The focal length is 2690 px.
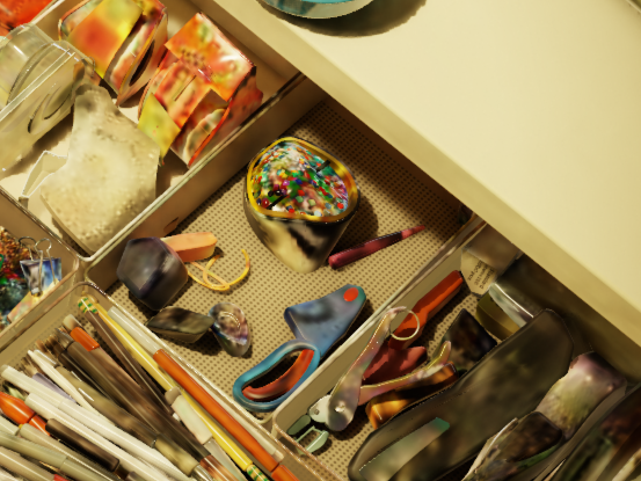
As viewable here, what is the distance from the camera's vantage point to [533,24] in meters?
1.662

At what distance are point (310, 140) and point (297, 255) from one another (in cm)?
10.0

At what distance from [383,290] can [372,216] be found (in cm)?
5.7

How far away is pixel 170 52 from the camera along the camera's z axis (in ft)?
5.811

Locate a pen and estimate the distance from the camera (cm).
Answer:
[218,469], 165.6 cm

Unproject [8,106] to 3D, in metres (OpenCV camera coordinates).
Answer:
(-0.199, -0.086, 1.724)

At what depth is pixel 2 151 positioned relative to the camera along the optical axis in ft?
5.770

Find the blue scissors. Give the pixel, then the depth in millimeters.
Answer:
(318, 337), 1728 millimeters

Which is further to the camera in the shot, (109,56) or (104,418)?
(109,56)

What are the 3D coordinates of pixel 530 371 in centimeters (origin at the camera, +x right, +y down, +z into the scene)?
(13.4, 8.3, 171.0)

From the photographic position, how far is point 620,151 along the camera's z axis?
1624 mm

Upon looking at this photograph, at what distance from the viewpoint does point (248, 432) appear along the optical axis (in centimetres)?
167.6

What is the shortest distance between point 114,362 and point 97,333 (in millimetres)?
26

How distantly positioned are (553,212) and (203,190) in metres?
0.287

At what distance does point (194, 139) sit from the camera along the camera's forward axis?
1770 mm

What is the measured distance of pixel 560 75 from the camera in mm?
1646

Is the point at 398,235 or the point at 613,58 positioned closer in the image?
the point at 613,58

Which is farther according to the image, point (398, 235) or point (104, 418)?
point (398, 235)

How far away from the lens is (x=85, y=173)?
1.753 meters
